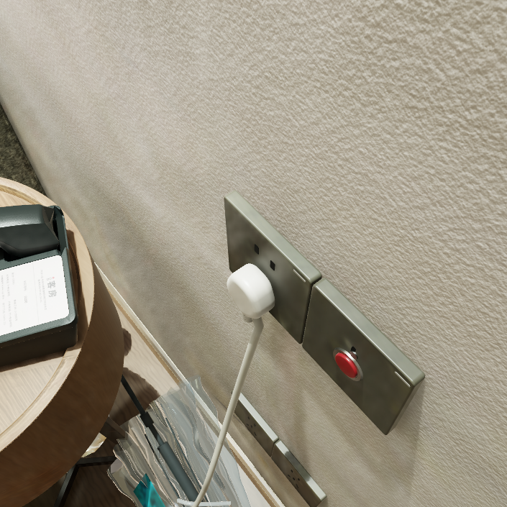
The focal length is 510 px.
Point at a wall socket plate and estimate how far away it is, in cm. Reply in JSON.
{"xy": [297, 306], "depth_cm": 33.4}
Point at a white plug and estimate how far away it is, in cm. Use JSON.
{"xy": [244, 284], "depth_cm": 34.0}
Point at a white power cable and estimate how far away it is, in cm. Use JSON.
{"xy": [229, 413], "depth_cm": 51.4}
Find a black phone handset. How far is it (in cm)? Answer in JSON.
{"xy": [10, 229], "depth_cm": 50.2}
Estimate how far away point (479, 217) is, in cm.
18.2
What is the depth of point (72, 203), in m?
0.93
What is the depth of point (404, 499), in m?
0.40
